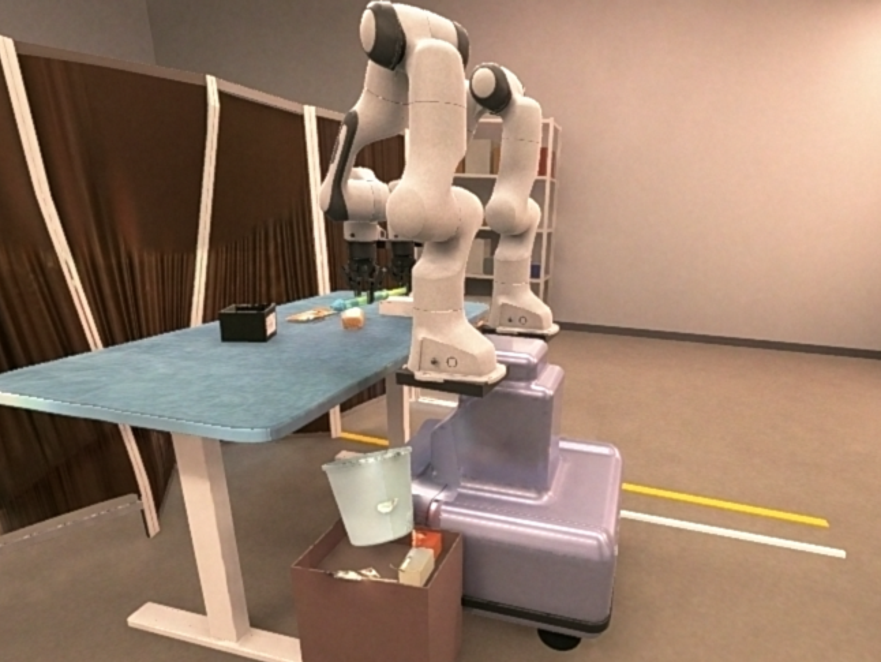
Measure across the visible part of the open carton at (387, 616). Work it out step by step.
Real size ~ 40.1 cm
Opposite edges: (296, 607), (462, 625)
Size in pixels = sqrt((462 - 296)**2 + (625 - 607)**2) = 167 px
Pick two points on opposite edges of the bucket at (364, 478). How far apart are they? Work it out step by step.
Real size ~ 16.3 cm
Opposite edges: (338, 506), (411, 490)
Size in pixels = sqrt((411 - 338)**2 + (506 - 490)**2) = 75 px
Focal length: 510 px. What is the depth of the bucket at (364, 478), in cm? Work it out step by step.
Depth = focal length * real size / size in pixels = 510 * 16.3 / 75 = 110.8 cm
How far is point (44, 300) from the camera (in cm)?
140.2
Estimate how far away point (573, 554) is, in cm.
118.8
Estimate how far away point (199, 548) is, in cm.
122.2
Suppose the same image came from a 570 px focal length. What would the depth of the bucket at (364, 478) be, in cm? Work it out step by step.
Depth = focal length * real size / size in pixels = 570 * 16.3 / 75 = 123.9 cm
